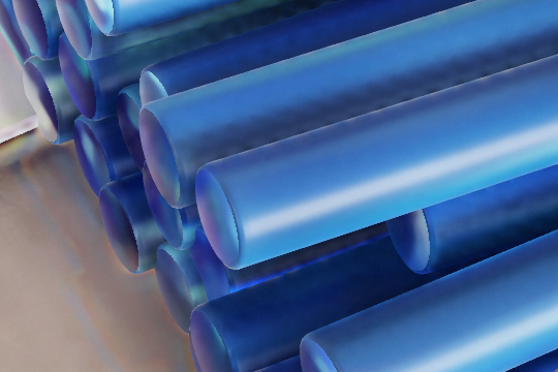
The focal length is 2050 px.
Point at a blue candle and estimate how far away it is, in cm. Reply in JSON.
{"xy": [465, 122], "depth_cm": 43.1}
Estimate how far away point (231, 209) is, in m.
0.414
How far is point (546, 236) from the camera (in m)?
0.439
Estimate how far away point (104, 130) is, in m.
0.505
